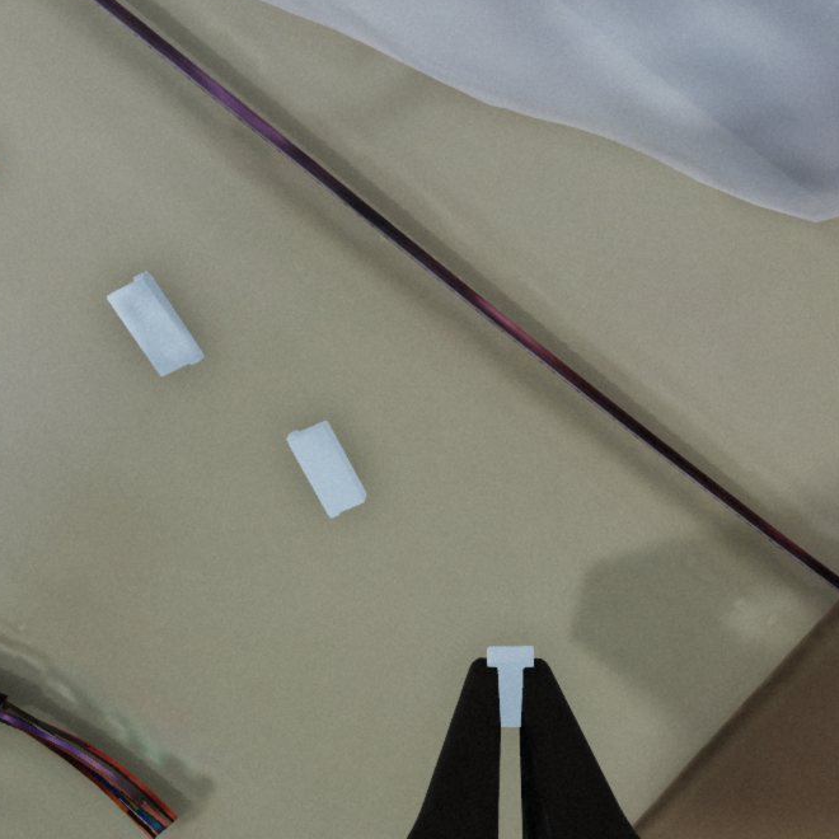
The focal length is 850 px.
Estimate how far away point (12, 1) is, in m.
0.110
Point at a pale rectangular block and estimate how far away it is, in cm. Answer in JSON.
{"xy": [164, 341], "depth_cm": 12.0}
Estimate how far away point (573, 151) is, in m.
0.116
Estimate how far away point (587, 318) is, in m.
0.123
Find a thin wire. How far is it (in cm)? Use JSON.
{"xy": [662, 448], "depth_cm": 12.5}
